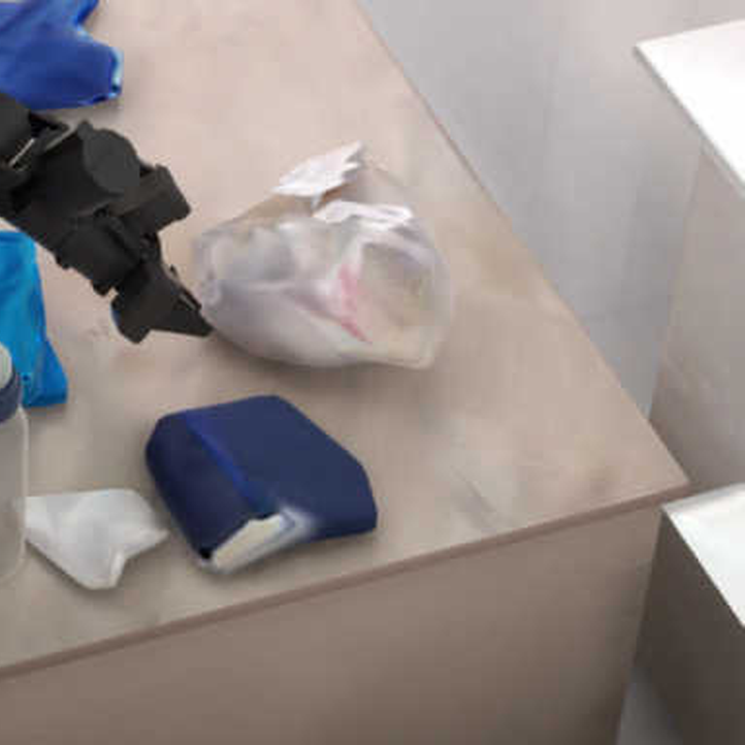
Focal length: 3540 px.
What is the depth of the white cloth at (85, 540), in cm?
295.9
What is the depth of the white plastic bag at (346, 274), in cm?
312.4
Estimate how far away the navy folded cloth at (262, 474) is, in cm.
305.6
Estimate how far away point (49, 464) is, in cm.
303.8
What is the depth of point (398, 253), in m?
3.05
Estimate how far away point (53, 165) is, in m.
2.87
